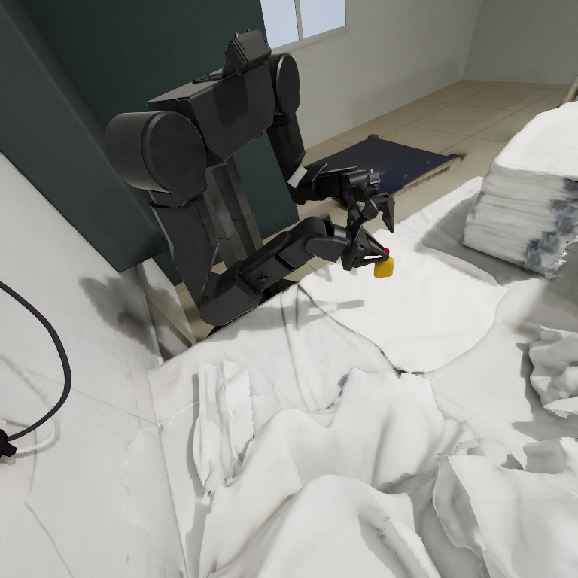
Prompt: Between the white towel at pixel <226, 420> and the spot at <166, 179>, what's closest to the camera?
Response: The spot at <166, 179>.

Prompt: So which is further, the spot at <219, 59> or the spot at <78, 328>?
Response: The spot at <219, 59>.

Prompt: For this image, determine the depth of the spot at <15, 194>.
Response: 57.4 cm.

Prompt: Is it the case that the spot at <185, 41> lies farther from the camera than the spot at <357, 262>? Reply YES or NO.
Response: YES.

Prompt: Estimate the distance from the camera to the spot at <289, 455>.
Response: 43.2 cm.

